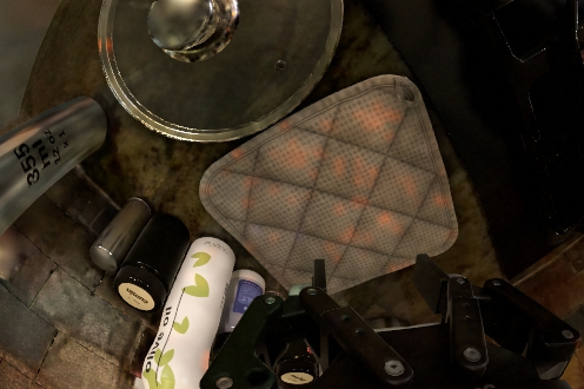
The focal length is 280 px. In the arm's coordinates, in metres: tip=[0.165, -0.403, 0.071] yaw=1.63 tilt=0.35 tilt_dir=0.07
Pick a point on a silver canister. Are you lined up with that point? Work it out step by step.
Silver canister: at (74, 138)
Spot straight below the gripper: (353, 197)
Gap right in the image ≈ -0.217 m
Gap up in the image ≈ 0.097 m
Image right, in the arm's axes = (cos(yaw), sin(yaw)) = (cos(1.63), sin(1.63)) = (-0.059, 0.998)
Image up, in the arm's axes = (-sin(yaw), cos(yaw)) = (-0.998, -0.059)
Move = gap right · image right + gap up · image up = -0.217 · (-0.059, 0.998) + 0.097 · (-0.998, -0.059) = (-0.084, -0.222) m
Goal = tip + move = (0.165, -0.403) + (-0.084, -0.222) = (0.081, -0.625) m
Length of the move = √((-0.084)² + (-0.222)²) = 0.237 m
Lined up (within 0.02 m)? 0.237 ≥ 0.02, so no
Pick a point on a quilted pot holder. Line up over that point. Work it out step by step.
Quilted pot holder: at (370, 149)
Spot straight below the gripper: (353, 197)
Gap right in the image ≈ 0.012 m
Gap up in the image ≈ 0.044 m
Image right, in the arm's axes = (cos(yaw), sin(yaw)) = (cos(1.63), sin(1.63)) = (-0.059, 0.998)
Image up, in the arm's axes = (-sin(yaw), cos(yaw)) = (-0.998, -0.059)
Move = gap right · image right + gap up · image up = 0.012 · (-0.059, 0.998) + 0.044 · (-0.998, -0.059) = (-0.045, 0.009) m
Goal = tip + move = (0.165, -0.403) + (-0.045, 0.009) = (0.120, -0.394) m
Length of the move = √((-0.045)² + 0.009²) = 0.046 m
Lined up to begin with (within 0.02 m)? 0.046 ≥ 0.02, so no
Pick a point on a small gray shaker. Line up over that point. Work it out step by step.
Small gray shaker: at (103, 252)
Spot straight below the gripper: (353, 197)
Gap right in the image ≈ -0.214 m
Gap up in the image ≈ 0.004 m
Image right, in the arm's axes = (cos(yaw), sin(yaw)) = (cos(1.63), sin(1.63)) = (-0.059, 0.998)
Image up, in the arm's axes = (-sin(yaw), cos(yaw)) = (-0.998, -0.059)
Move = gap right · image right + gap up · image up = -0.214 · (-0.059, 0.998) + 0.004 · (-0.998, -0.059) = (0.009, -0.214) m
Goal = tip + move = (0.165, -0.403) + (0.009, -0.214) = (0.174, -0.617) m
Length of the move = √(0.009² + (-0.214)²) = 0.214 m
Lined up to begin with (within 0.02 m)? 0.214 ≥ 0.02, so no
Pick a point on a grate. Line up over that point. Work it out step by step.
Grate: at (536, 146)
Spot straight below the gripper: (353, 197)
Gap right in the image ≈ 0.153 m
Gap up in the image ≈ 0.069 m
Image right, in the arm's axes = (cos(yaw), sin(yaw)) = (cos(1.63), sin(1.63)) = (-0.059, 0.998)
Image up, in the arm's axes = (-sin(yaw), cos(yaw)) = (-0.998, -0.059)
Move = gap right · image right + gap up · image up = 0.153 · (-0.059, 0.998) + 0.069 · (-0.998, -0.059) = (-0.078, 0.149) m
Goal = tip + move = (0.165, -0.403) + (-0.078, 0.149) = (0.087, -0.254) m
Length of the move = √((-0.078)² + 0.149²) = 0.168 m
Lined up to begin with (within 0.02 m)? 0.168 ≥ 0.02, so no
